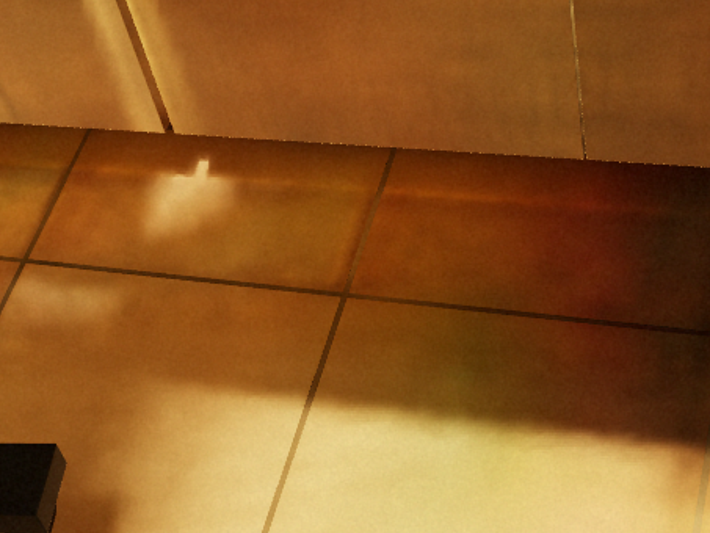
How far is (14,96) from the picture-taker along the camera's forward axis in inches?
61.37

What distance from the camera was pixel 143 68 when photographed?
1481mm

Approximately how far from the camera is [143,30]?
1434mm

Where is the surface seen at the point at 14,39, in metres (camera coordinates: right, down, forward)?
(-0.335, -0.224, 1.491)

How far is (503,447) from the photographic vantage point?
52.75 inches

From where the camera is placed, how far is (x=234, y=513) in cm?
134.4

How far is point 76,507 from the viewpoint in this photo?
1377 millimetres

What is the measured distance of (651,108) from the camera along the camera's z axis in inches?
53.10

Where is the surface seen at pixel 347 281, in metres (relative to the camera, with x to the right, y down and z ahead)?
(-0.008, 0.014, 1.489)

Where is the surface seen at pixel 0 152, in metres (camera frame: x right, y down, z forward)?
(-0.398, -0.128, 1.698)

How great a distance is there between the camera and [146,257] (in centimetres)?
155.6

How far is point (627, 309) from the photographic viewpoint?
1410 millimetres
